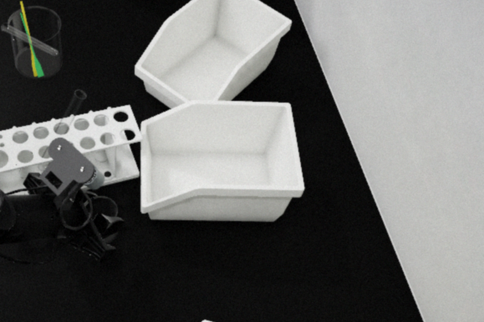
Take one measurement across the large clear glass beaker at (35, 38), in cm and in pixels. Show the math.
True size ≈ 12.1 cm
Edges: (34, 5), (38, 79)
Size in pixels = √((38 − 34)² + (79 − 5)²) = 74 px
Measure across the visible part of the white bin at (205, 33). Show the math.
True size ≈ 18.6 cm
Edges: (165, 20), (254, 79)
Size in pixels = √((254 − 165)² + (79 − 20)²) = 107 px
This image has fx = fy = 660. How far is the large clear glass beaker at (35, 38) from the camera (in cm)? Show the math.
Distance = focal length × true size / size in pixels = 660 × 12.1 / 74 = 107.9 cm
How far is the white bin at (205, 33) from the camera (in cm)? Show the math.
Distance = focal length × true size / size in pixels = 660 × 18.6 / 107 = 114.7 cm
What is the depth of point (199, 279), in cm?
94.2
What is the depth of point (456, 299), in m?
0.85
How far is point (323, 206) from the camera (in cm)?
102.8
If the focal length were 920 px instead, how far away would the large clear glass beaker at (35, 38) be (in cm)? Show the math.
Distance = focal length × true size / size in pixels = 920 × 12.1 / 74 = 150.4 cm
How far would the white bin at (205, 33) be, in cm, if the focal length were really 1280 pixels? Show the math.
Distance = focal length × true size / size in pixels = 1280 × 18.6 / 107 = 222.5 cm
